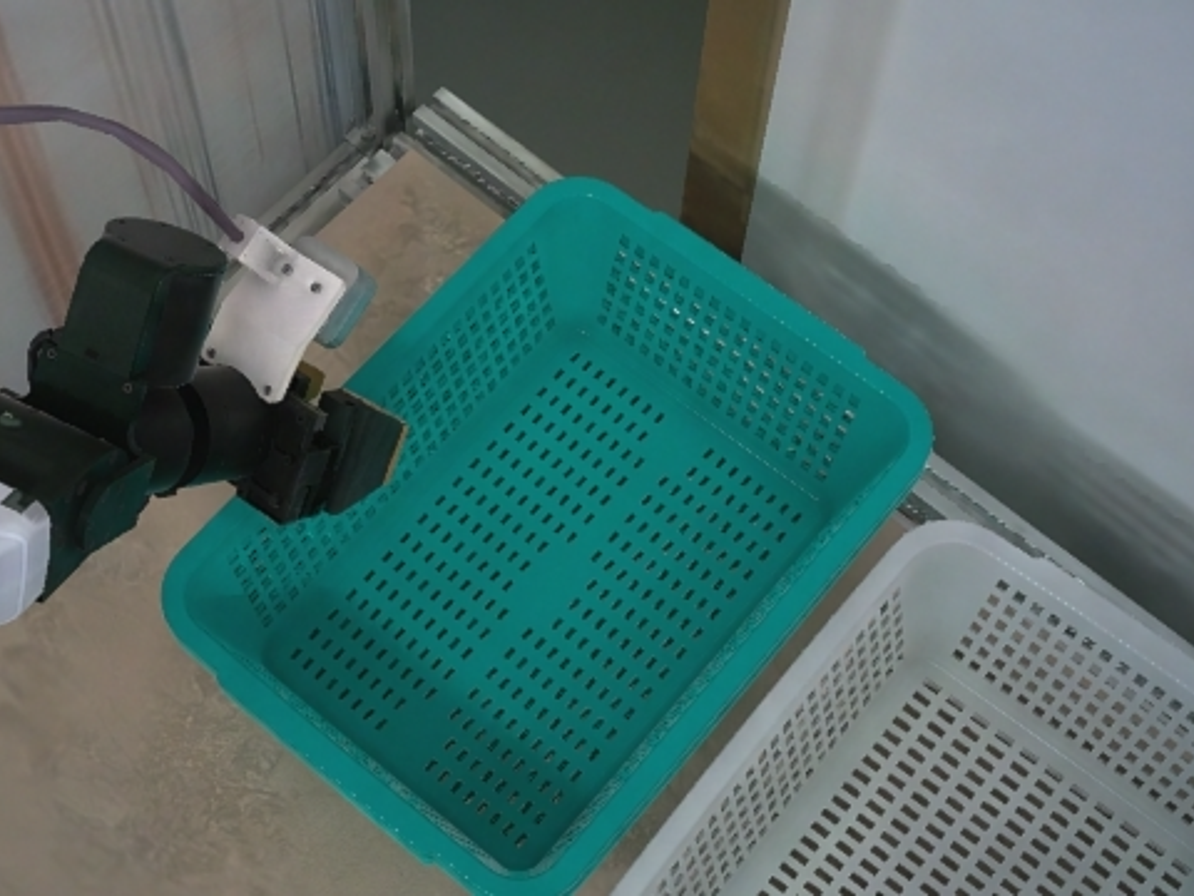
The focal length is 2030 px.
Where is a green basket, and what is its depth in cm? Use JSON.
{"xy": [406, 807], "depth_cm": 98.2}
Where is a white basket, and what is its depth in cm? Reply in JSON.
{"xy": [968, 566], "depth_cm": 106.4}
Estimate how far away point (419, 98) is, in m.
2.230
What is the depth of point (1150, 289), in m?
1.040
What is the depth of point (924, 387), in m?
1.276
